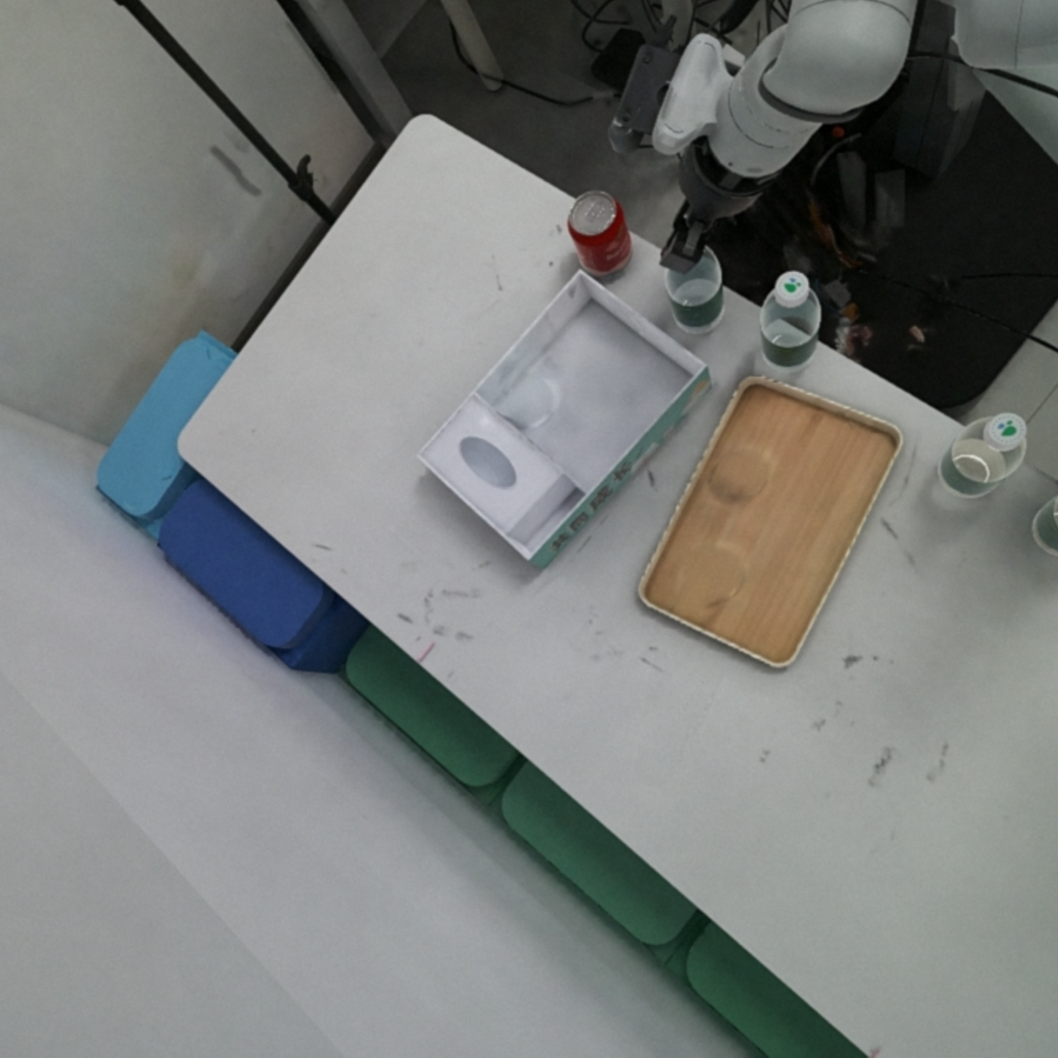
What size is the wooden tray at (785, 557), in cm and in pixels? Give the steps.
True span ≈ 30.1 cm
Edges: (709, 635), (827, 400)
Apparent span = sqrt((827 - 709)^2 + (635 - 400)^2) = 263 px
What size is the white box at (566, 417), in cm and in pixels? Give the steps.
True span ≈ 30.4 cm
Edges: (480, 515), (650, 323)
Apparent span = sqrt((650 - 480)^2 + (515 - 323)^2) = 256 px
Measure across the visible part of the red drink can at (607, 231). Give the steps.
True span ≈ 6.4 cm
Edges: (574, 242), (626, 226)
Apparent span = sqrt((626 - 574)^2 + (242 - 226)^2) = 54 px
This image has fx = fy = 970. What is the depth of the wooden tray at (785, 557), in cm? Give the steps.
Depth = focal length * true span / apparent span = 970 * 30.1 / 263 = 111.0 cm
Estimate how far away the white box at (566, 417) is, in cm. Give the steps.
Depth = focal length * true span / apparent span = 970 * 30.4 / 256 = 115.2 cm
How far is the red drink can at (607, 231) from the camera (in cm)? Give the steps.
Depth = focal length * true span / apparent span = 970 * 6.4 / 54 = 115.0 cm
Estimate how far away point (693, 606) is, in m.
1.123
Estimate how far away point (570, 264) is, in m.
1.254
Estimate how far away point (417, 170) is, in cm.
135.4
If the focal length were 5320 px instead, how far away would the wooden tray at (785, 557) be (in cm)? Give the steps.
Depth = focal length * true span / apparent span = 5320 * 30.1 / 263 = 608.9 cm
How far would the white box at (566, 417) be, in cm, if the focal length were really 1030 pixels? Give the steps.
Depth = focal length * true span / apparent span = 1030 * 30.4 / 256 = 122.3 cm
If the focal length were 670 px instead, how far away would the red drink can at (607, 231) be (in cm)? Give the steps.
Depth = focal length * true span / apparent span = 670 * 6.4 / 54 = 79.4 cm
